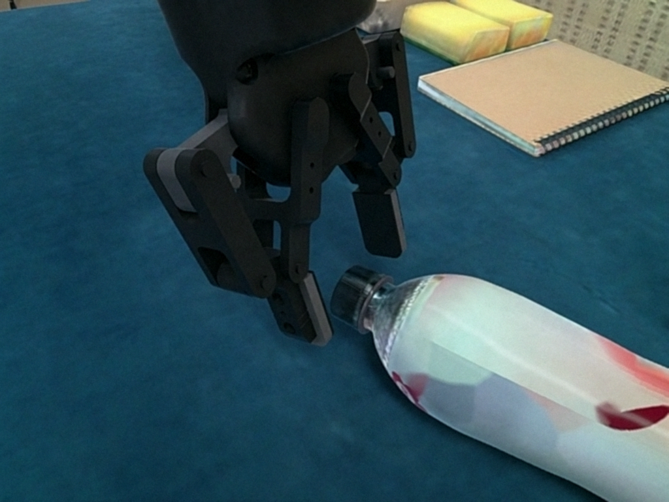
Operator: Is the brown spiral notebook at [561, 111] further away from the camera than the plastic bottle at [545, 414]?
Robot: yes
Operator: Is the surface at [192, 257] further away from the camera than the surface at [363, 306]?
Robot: yes
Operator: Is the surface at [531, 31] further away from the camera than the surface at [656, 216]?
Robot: yes
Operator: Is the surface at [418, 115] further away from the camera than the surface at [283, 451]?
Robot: yes
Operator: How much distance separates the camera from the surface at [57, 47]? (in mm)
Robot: 581
